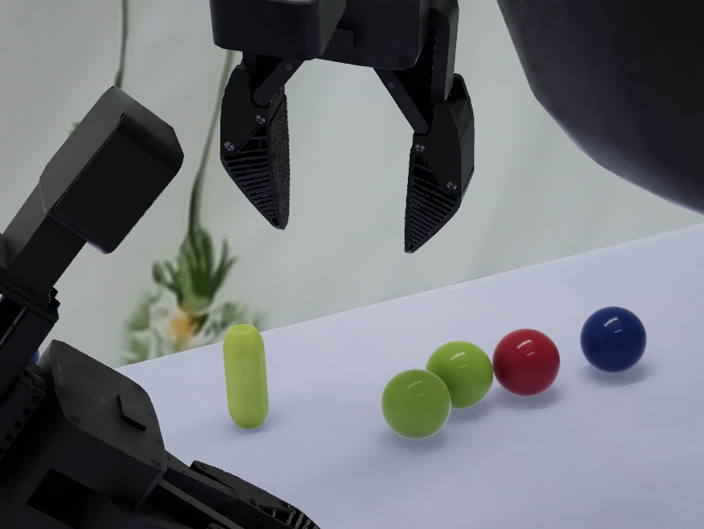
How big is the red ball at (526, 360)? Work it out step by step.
True size: about 3.4 cm
Edge pixels: (526, 328), (526, 396)
Size in the image = 396 - 328 = 68 px
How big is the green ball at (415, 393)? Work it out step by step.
True size: about 3.4 cm
Edge pixels: (415, 368), (415, 439)
Size in the image = 439 - 368 = 71 px
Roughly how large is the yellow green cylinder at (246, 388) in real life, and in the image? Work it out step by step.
True size: about 5.3 cm
Edge pixels: (241, 324), (250, 429)
Size in the image = sqrt((250 - 241)^2 + (429 - 324)^2) = 105 px
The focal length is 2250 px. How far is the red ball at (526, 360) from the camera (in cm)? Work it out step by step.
Depth = focal length * true size / size in the image = 2250 * 3.4 / 68 = 112.5 cm
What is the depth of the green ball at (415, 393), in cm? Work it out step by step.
Depth = focal length * true size / size in the image = 2250 * 3.4 / 71 = 107.7 cm
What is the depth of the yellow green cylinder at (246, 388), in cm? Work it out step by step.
Depth = focal length * true size / size in the image = 2250 * 5.3 / 105 = 113.6 cm
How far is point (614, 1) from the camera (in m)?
0.543
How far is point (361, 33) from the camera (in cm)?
100.2
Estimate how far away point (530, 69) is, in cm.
60.7
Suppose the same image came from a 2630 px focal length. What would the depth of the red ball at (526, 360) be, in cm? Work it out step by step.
Depth = focal length * true size / size in the image = 2630 * 3.4 / 68 = 131.5 cm
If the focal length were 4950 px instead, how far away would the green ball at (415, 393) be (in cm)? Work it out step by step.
Depth = focal length * true size / size in the image = 4950 * 3.4 / 71 = 237.0 cm
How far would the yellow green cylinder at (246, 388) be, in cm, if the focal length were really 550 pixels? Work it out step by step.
Depth = focal length * true size / size in the image = 550 * 5.3 / 105 = 27.8 cm
